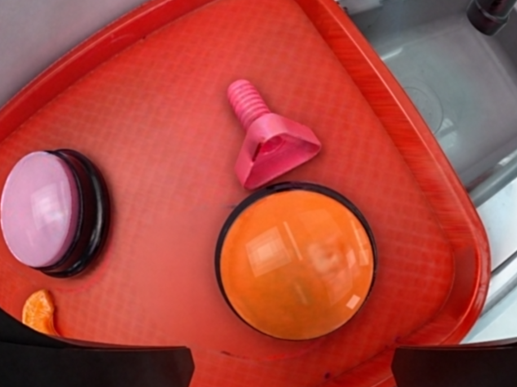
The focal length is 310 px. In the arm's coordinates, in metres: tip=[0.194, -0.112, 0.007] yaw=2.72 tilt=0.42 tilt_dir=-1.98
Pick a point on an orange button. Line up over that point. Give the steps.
Orange button: pixel (318, 273)
Going straight down, the gripper lands at: (292, 336)
Offset right in the image ≈ 0.010 m
Offset up in the image ≈ 0.031 m
Image right, in the arm's axes = (cos(yaw), sin(yaw)) = (cos(2.72), sin(2.72)) = (-0.912, 0.409)
Image up, in the arm's axes = (-sin(yaw), cos(yaw)) = (-0.409, -0.912)
Move = offset right · image right + offset up · image up = 0.010 · (-0.912, 0.409) + 0.031 · (-0.409, -0.912) = (-0.022, -0.024) m
Target = tip + move = (0.194, -0.112) + (-0.022, -0.024) = (0.172, -0.136) m
Distance to move = √((-0.022)² + (-0.024)²) = 0.033 m
Lined up already (within 0.02 m)? 0.033 ≥ 0.02, so no
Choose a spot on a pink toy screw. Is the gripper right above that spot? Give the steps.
Pink toy screw: pixel (268, 142)
Going straight down, the gripper lands at: (292, 336)
Offset right in the image ≈ -0.014 m
Offset up in the image ≈ 0.099 m
Image right, in the arm's axes = (cos(yaw), sin(yaw)) = (cos(2.72), sin(2.72)) = (-0.912, 0.409)
Image up, in the arm's axes = (-sin(yaw), cos(yaw)) = (-0.409, -0.912)
Move = offset right · image right + offset up · image up = -0.014 · (-0.912, 0.409) + 0.099 · (-0.409, -0.912) = (-0.028, -0.096) m
Target = tip + move = (0.194, -0.112) + (-0.028, -0.096) = (0.166, -0.208) m
Distance to move = √((-0.028)² + (-0.096)²) = 0.100 m
Lined up (within 0.02 m)? 0.100 ≥ 0.02, so no
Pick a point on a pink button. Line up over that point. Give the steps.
Pink button: pixel (35, 201)
Going straight down, the gripper lands at: (292, 336)
Offset right in the image ≈ -0.147 m
Offset up in the image ≈ 0.058 m
Image right, in the arm's axes = (cos(yaw), sin(yaw)) = (cos(2.72), sin(2.72)) = (-0.912, 0.409)
Image up, in the arm's axes = (-sin(yaw), cos(yaw)) = (-0.409, -0.912)
Move = offset right · image right + offset up · image up = -0.147 · (-0.912, 0.409) + 0.058 · (-0.409, -0.912) = (0.110, -0.113) m
Target = tip + move = (0.194, -0.112) + (0.110, -0.113) = (0.304, -0.225) m
Distance to move = √(0.110² + (-0.113)²) = 0.158 m
Lined up already (within 0.02 m)? 0.158 ≥ 0.02, so no
